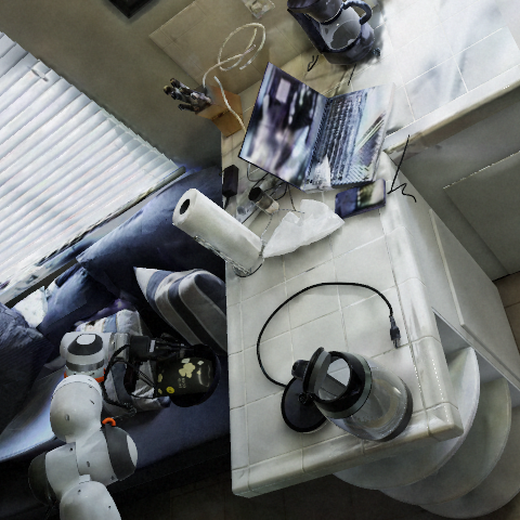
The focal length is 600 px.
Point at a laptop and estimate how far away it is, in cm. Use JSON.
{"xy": [351, 127], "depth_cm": 173.2}
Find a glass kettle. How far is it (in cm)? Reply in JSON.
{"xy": [352, 385], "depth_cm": 112.9}
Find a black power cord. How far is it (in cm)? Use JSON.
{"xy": [394, 330], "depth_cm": 134.5}
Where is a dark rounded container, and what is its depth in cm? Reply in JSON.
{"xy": [189, 401], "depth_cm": 168.8}
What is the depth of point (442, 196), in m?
1.84
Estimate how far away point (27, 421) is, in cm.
261.1
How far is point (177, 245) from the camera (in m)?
2.46
